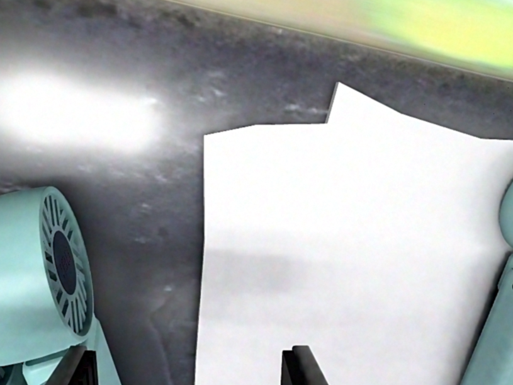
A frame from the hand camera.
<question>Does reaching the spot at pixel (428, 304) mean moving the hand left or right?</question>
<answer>right</answer>
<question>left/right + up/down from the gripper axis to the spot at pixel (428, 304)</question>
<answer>right by 14.5 centimeters; down by 5.2 centimeters</answer>
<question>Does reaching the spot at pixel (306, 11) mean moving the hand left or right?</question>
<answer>right</answer>
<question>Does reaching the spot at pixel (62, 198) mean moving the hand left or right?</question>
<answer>left</answer>
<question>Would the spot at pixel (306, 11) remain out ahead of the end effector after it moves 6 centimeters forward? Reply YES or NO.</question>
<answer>YES</answer>
